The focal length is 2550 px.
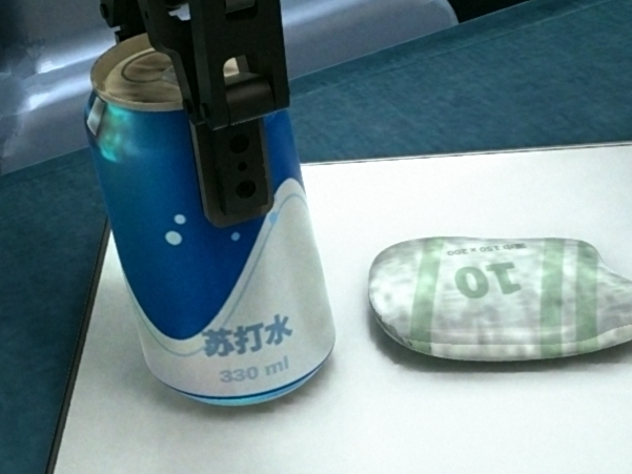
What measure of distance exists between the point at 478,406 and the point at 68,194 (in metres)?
0.236

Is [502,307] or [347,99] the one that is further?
[347,99]

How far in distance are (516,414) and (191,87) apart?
0.157 m

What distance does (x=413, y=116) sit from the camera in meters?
1.026

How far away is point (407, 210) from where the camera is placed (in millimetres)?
952

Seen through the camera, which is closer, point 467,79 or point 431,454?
point 431,454

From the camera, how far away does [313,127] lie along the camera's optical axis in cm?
102.7

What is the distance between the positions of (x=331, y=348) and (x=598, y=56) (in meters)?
0.255

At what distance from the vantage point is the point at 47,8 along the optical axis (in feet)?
3.938

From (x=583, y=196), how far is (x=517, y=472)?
6.92 inches

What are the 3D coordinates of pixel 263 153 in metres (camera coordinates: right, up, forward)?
(-0.016, 0.026, 0.791)

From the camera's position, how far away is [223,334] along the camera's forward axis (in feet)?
2.703

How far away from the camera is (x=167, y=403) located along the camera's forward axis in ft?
2.808

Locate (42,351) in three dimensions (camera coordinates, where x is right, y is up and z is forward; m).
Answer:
(-0.096, -0.040, 0.901)

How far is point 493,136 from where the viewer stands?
1004 millimetres

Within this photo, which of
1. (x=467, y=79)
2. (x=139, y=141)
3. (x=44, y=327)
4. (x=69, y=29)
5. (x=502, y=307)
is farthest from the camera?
(x=69, y=29)

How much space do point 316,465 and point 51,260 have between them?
18.5cm

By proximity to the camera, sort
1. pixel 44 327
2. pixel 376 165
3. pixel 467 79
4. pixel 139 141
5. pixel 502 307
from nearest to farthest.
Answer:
pixel 139 141
pixel 502 307
pixel 44 327
pixel 376 165
pixel 467 79

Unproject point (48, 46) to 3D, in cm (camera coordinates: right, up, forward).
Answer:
(-12.7, 9.0, 120.8)

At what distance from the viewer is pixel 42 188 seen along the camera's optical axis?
3.306ft

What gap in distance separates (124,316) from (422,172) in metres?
0.139

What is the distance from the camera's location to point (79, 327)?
912 millimetres
